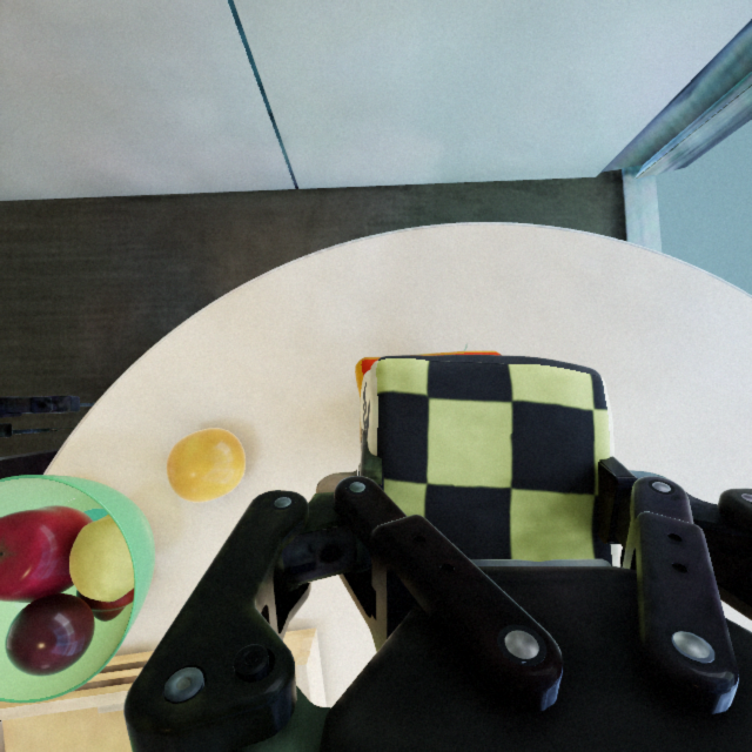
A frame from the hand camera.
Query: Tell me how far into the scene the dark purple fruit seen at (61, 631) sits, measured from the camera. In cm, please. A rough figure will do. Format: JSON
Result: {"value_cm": 31}
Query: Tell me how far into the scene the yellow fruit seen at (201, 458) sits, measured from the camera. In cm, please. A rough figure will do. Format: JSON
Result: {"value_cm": 34}
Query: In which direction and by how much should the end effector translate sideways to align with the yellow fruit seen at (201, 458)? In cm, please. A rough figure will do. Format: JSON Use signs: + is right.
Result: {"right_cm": -17}
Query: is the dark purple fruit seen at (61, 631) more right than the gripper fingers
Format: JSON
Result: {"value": false}
